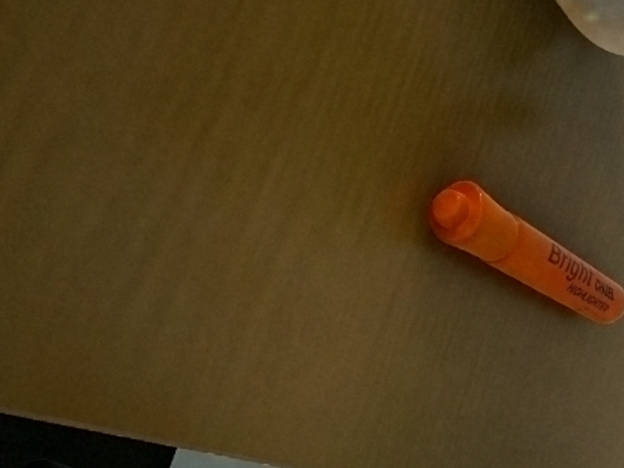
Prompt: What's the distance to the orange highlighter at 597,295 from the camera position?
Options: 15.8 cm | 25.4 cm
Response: 25.4 cm

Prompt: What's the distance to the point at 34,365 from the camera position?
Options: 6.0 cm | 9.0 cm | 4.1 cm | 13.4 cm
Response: 13.4 cm

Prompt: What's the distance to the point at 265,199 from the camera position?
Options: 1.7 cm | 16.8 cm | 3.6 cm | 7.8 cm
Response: 16.8 cm

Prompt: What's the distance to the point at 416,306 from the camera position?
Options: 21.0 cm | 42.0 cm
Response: 21.0 cm

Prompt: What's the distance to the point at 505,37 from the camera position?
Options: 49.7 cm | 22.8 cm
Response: 22.8 cm

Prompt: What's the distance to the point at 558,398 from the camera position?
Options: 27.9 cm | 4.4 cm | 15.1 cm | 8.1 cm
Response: 27.9 cm

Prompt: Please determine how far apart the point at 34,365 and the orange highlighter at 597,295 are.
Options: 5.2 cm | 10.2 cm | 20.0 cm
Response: 20.0 cm

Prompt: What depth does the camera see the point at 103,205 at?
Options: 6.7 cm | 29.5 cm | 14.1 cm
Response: 14.1 cm

